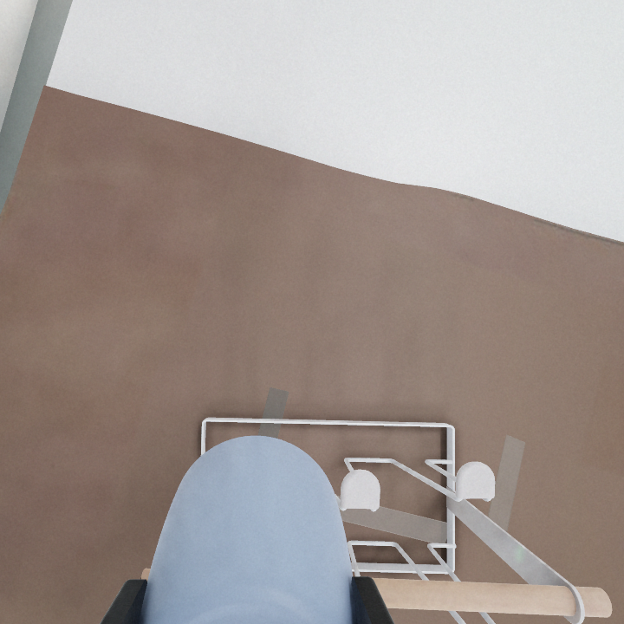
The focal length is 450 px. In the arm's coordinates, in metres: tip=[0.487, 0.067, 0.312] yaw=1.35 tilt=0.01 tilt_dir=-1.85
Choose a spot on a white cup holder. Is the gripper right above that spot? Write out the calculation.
White cup holder: pixel (552, 591)
Going straight down, the gripper lands at: (262, 434)
Error right in the image ≈ 0.158 m
Error up in the image ≈ -0.051 m
Image right, in the arm's axes = (cos(yaw), sin(yaw)) = (cos(1.35), sin(1.35)) = (0.219, 0.976)
Image up, in the arm's axes = (-sin(yaw), cos(yaw)) = (-0.976, 0.219)
Move = error right × image right + error up × image up = 0.158 × (0.219, 0.976) + (-0.051) × (-0.976, 0.219) = (0.084, 0.143) m
Target = tip + move = (0.487, 0.067) + (0.084, 0.143) = (0.571, 0.210) m
Distance to move = √(0.084² + 0.143²) = 0.166 m
Lined up (within 0.02 m)? 0.166 ≥ 0.02, so no
